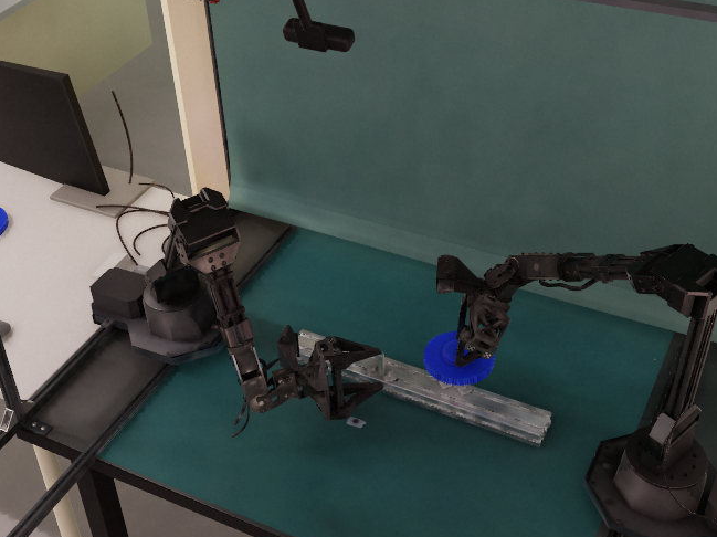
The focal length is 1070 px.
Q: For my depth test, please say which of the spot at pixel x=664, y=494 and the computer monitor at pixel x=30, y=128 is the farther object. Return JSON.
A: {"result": "computer monitor at pixel x=30, y=128"}
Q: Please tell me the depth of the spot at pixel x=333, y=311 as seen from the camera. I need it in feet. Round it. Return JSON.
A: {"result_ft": 7}
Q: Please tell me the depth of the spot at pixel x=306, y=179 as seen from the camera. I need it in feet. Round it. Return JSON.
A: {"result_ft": 8}
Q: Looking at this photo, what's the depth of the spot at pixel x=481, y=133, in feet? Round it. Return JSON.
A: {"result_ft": 7}
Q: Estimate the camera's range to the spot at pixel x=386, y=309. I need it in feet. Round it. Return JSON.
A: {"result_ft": 7}
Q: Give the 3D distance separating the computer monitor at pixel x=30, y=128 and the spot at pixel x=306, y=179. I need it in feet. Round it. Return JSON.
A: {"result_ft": 2}
